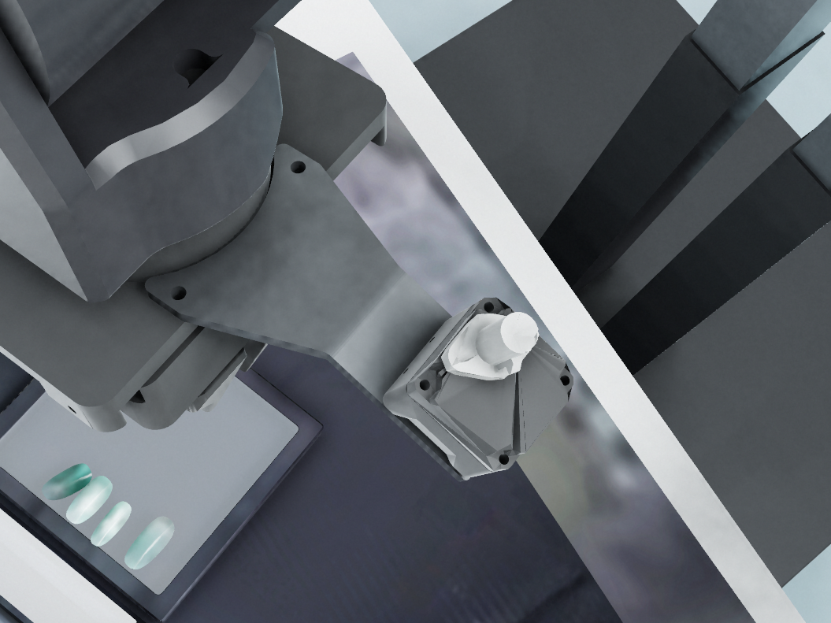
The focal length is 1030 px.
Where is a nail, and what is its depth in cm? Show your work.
Pixel: (90, 505)
Endpoints: (68, 520), (109, 480)
Span in the image = sqrt((109 - 68)^2 + (520 - 480)^2) = 57 px
Physical span ≈ 1.9 cm
Depth = focal length * physical span / span in the image = 1030 * 1.9 / 57 = 34.3 cm
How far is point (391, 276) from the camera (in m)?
0.215
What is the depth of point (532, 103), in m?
1.024
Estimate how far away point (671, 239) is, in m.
1.004
